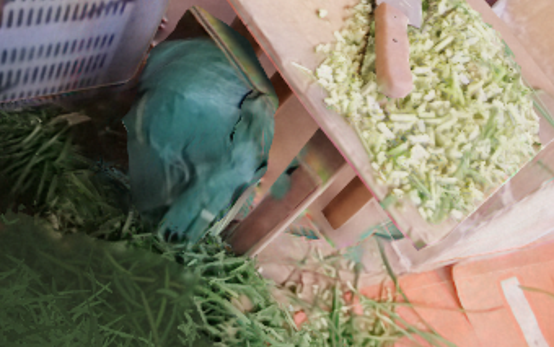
Find the distance between the surface at column 336, row 21 and the camera. [centimeters]

50.8 centimetres

what is distance between the low stool at column 271, row 210 and the teal bag at column 212, row 79
[centimeters]

18.3 centimetres

Camera-to-low stool at column 271, row 210 range (centimeters)?

64.5 centimetres

Report the depth value at the surface at column 225, row 170. [centimeters]

59.1 centimetres

what is distance of the teal bag at column 212, row 79 to the camera
[centimeters]

55.8 centimetres

If you measured straight from the surface at column 167, row 282 to the surface at column 445, row 132 with a ruler, what would you get (centimeters)?

38.5 centimetres

Which of these two is further from the camera: the surface at column 365, row 25, the surface at column 167, row 282?

the surface at column 167, row 282

